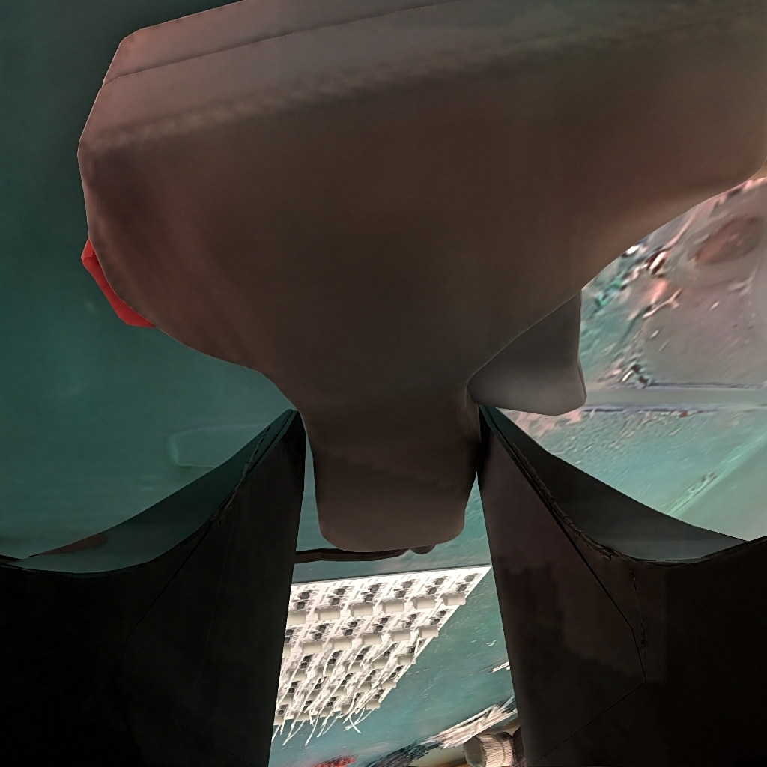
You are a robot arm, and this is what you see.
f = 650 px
| lateral correction for the white rectangular panel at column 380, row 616 | left 2 millimeters |
| forward gap from fingertips along the approach axis to the white rectangular panel | 29 millimeters |
